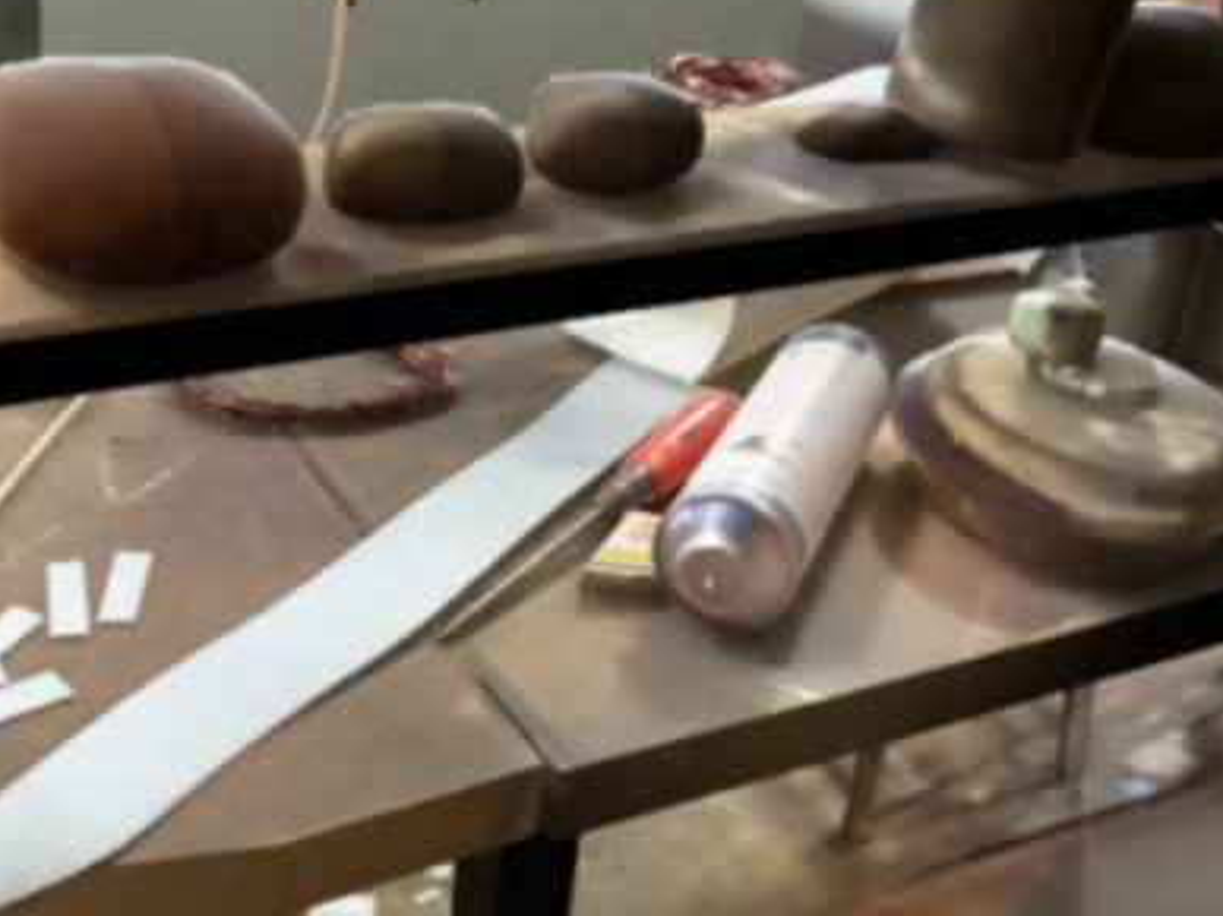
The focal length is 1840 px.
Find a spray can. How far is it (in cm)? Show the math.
Location: (772, 443)
Endpoints: (714, 442), (836, 506)
Apparent size = √((836 − 714)² + (506 − 442)²) = 138 px
Physical size ≈ 6.4 cm
Distance = focal length × physical size ÷ apparent size = 1840 × 6.4 ÷ 138 = 85.3 cm
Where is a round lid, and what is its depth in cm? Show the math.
Location: (1101, 481)
Endpoints: (962, 338), (1189, 565)
Apparent size = √((1189 − 962)² + (565 − 338)²) = 321 px
Physical size ≈ 16.0 cm
Distance = focal length × physical size ÷ apparent size = 1840 × 16.0 ÷ 321 = 91.7 cm
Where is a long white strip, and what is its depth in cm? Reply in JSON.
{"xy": [273, 661], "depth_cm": 76.1}
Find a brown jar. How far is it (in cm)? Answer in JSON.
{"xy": [978, 80], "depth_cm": 70.2}
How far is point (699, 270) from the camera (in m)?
0.618
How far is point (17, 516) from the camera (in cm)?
84.9
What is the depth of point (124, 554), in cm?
82.5
